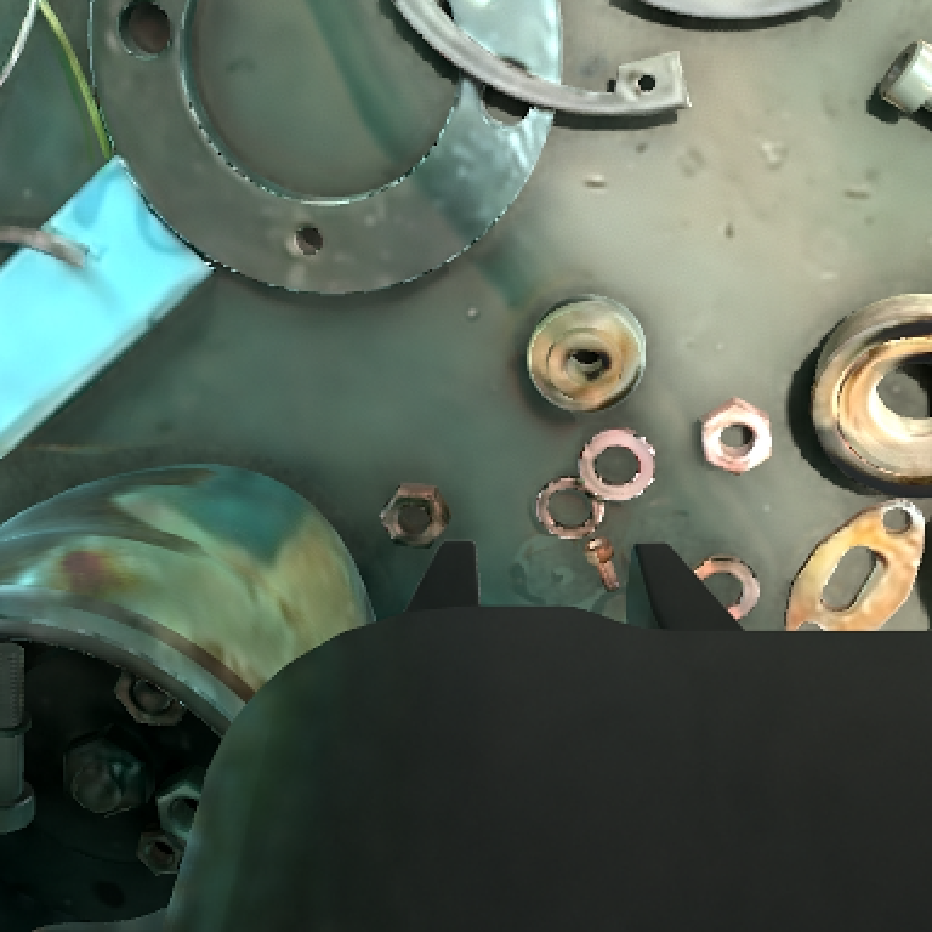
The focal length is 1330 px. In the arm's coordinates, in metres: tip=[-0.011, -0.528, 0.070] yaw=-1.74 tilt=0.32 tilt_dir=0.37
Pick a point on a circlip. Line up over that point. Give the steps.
Circlip: pixel (501, 78)
Spot straight below the gripper: (591, 346)
Offset right in the picture ≈ -0.016 m
Offset up in the picture ≈ 0.047 m
Picture right, in the arm's axes = (cos(yaw), sin(yaw)) = (cos(-1.74), sin(-1.74)) = (-0.168, -0.986)
Picture up, in the arm's axes = (-sin(yaw), cos(yaw)) = (0.986, -0.168)
Move = offset right × picture right + offset up × picture up = -0.016 × (-0.168, -0.986) + 0.047 × (0.986, -0.168) = (0.049, 0.008) m
New position = tip + move = (-0.011, -0.528) + (0.049, 0.008) = (0.038, -0.520) m
Distance to move = √(0.049² + 0.008²) = 0.050 m
Lined up to begin with (within 0.02 m)? 0.050 ≥ 0.02, so no
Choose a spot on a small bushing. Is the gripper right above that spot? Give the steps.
Small bushing: pixel (600, 379)
Spot straight below the gripper: (591, 346)
Offset right in the picture ≈ 0.002 m
Offset up in the picture ≈ -0.003 m
Picture right, in the arm's axes = (cos(yaw), sin(yaw)) = (cos(-1.74), sin(-1.74)) = (-0.168, -0.986)
Picture up, in the arm's axes = (-sin(yaw), cos(yaw)) = (0.986, -0.168)
Move = offset right × picture right + offset up × picture up = 0.002 × (-0.168, -0.986) + (-0.003) × (0.986, -0.168) = (-0.003, -0.001) m
New position = tip + move = (-0.011, -0.528) + (-0.003, -0.001) = (-0.014, -0.529) m
Distance to move = √((-0.003)² + (-0.001)²) = 0.003 m
Lined up (within 0.02 m)? 0.003 < 0.02, so yes
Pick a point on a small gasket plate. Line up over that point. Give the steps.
Small gasket plate: pixel (879, 598)
Spot straight below the gripper: (591, 346)
Offset right in the picture ≈ 0.055 m
Offset up in the picture ≈ -0.045 m
Picture right, in the arm's axes = (cos(yaw), sin(yaw)) = (cos(-1.74), sin(-1.74)) = (-0.168, -0.986)
Picture up, in the arm's axes = (-sin(yaw), cos(yaw)) = (0.986, -0.168)
Move = offset right × picture right + offset up × picture up = 0.055 × (-0.168, -0.986) + (-0.045) × (0.986, -0.168) = (-0.054, -0.047) m
New position = tip + move = (-0.011, -0.528) + (-0.054, -0.047) = (-0.065, -0.575) m
Distance to move = √((-0.054)² + (-0.047)²) = 0.072 m
Lined up to begin with (within 0.02 m)? 0.072 ≥ 0.02, so no
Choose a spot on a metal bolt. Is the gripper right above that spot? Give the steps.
Metal bolt: pixel (6, 717)
Spot straight below the gripper: (591, 346)
Offset right in the picture ≈ -0.096 m
Offset up in the picture ≈ -0.057 m
Picture right, in the arm's axes = (cos(yaw), sin(yaw)) = (cos(-1.74), sin(-1.74)) = (-0.168, -0.986)
Picture up, in the arm's axes = (-sin(yaw), cos(yaw)) = (0.986, -0.168)
Move = offset right × picture right + offset up × picture up = -0.096 × (-0.168, -0.986) + (-0.057) × (0.986, -0.168) = (-0.040, 0.104) m
New position = tip + move = (-0.011, -0.528) + (-0.040, 0.104) = (-0.051, -0.424) m
Distance to move = √((-0.040)² + 0.104²) = 0.111 m
Lined up (within 0.02 m)? 0.111 ≥ 0.02, so no
